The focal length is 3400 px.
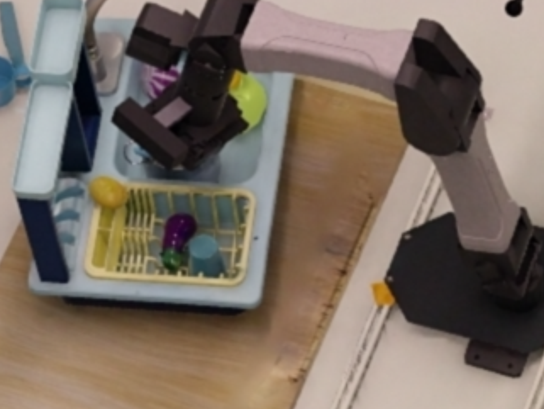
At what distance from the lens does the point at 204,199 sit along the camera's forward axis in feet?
13.005

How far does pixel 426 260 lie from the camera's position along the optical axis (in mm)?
3976

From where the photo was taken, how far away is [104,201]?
392.5 centimetres

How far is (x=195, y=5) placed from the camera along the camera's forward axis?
13.886 feet

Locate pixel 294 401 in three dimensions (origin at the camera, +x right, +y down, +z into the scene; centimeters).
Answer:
(2.5, 22.5, 389.9)

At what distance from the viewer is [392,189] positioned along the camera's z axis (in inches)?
159.88

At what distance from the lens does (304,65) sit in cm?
365.4

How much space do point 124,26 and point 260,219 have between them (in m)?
0.329

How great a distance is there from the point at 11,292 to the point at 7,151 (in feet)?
0.702

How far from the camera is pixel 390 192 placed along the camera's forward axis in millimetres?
4059

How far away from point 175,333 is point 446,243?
0.334 m

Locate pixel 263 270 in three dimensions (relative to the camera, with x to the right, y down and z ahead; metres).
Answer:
(-0.010, 0.076, 3.891)

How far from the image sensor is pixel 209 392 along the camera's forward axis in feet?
12.822

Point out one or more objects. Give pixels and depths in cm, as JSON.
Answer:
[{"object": "yellow dish rack", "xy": [112, 228], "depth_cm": 392.9}, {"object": "purple eggplant", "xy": [172, 258], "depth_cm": 393.6}, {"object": "light blue toy sink", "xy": [56, 107], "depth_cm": 381.1}]
